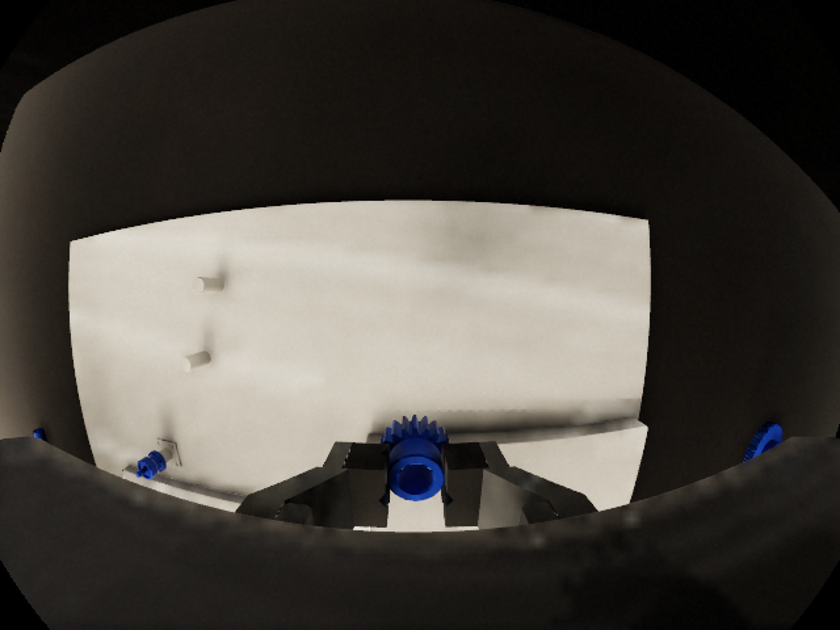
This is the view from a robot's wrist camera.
Operator: How much lateral travel brings the tool tip in line with the small blue stepped cylinder @ [148, 469] (m)? Reply in plain English.
Robot: The lateral move that lines the hand up with the small blue stepped cylinder @ [148, 469] is 0.149 m left.
Operator: Along the gripper's pointing direction, would the small blue stepped cylinder @ [148, 469] lie beyond a 0.02 m advance? Write 1 for yes and 0 for no.
Robot: 1
